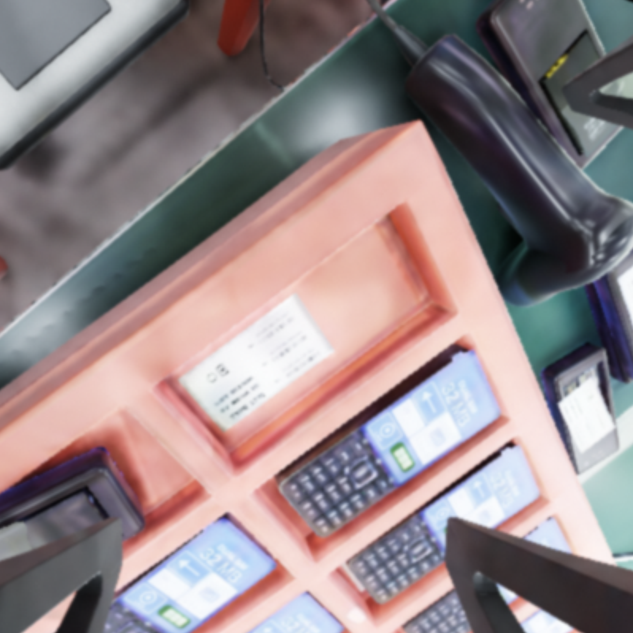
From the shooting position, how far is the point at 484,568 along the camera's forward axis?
0.325 ft

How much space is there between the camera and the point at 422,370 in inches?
8.11

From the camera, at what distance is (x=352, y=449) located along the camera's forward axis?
19.6 centimetres

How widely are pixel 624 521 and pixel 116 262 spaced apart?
53.6 centimetres

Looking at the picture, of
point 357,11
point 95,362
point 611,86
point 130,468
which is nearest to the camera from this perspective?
point 95,362

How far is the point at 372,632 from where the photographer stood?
238 millimetres

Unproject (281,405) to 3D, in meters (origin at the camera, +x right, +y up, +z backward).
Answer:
(-0.019, -0.043, -0.193)

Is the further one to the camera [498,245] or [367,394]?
[498,245]

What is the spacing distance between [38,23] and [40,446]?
2.413 feet

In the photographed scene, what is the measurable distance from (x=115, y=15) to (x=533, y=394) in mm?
782

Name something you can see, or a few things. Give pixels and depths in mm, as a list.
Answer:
- white label (267, 370): 185 mm
- black barcode scanner (551, 210): 229 mm

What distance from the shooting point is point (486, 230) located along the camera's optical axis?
0.943ft

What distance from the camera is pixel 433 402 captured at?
205 mm

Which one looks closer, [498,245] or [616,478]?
[498,245]

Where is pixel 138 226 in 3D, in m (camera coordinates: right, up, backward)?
(-0.095, 0.047, -0.205)

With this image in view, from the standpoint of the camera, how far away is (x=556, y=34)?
248 millimetres

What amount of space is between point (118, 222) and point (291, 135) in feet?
2.601

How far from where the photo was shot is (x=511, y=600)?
0.278m
